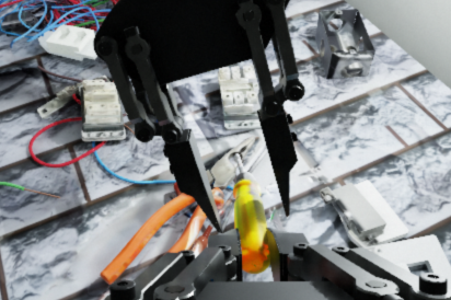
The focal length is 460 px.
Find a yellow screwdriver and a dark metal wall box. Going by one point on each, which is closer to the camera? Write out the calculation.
Yellow screwdriver: pixel (256, 263), depth ≈ 20.8 cm
Dark metal wall box: pixel (345, 66), depth ≈ 59.3 cm
Compare the depths: 20.8 < 59.3
Closer to the camera: yellow screwdriver
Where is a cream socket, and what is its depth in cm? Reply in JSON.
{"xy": [97, 95], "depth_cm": 54.4}
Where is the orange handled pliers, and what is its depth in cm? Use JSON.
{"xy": [131, 247], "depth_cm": 44.4}
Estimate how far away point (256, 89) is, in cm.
58.0
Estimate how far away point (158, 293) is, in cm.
11.8
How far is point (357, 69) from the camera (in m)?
0.616
